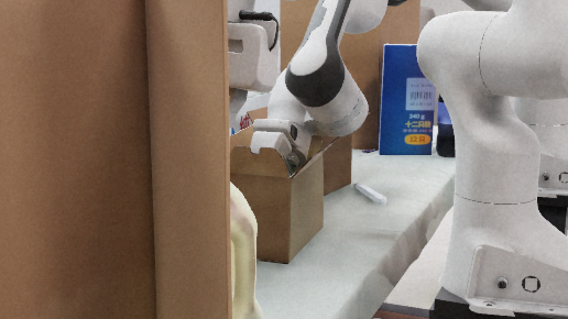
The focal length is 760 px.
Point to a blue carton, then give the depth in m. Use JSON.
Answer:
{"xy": [407, 95], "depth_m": 1.967}

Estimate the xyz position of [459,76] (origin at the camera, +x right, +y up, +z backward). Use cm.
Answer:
(23.3, 11.1, -101.7)

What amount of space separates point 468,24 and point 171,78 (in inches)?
17.47

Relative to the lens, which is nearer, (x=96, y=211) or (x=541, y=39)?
(x=96, y=211)

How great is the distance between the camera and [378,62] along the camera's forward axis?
6.576 ft

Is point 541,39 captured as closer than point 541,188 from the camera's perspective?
Yes

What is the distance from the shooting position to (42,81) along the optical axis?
73.3 centimetres

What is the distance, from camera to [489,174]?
1008 mm

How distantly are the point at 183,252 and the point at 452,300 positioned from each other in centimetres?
42.8

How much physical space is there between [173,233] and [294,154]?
20.24 inches

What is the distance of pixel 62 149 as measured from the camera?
0.762m

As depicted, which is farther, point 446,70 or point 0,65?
point 446,70

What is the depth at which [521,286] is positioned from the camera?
1.017 meters

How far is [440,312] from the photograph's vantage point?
1.043 meters

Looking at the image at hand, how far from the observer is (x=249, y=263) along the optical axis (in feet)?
2.882

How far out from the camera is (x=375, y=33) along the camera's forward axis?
6.533 ft

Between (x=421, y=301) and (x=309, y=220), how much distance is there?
112.6 centimetres

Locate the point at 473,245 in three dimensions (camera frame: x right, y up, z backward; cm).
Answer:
(25.4, -11.6, -102.5)
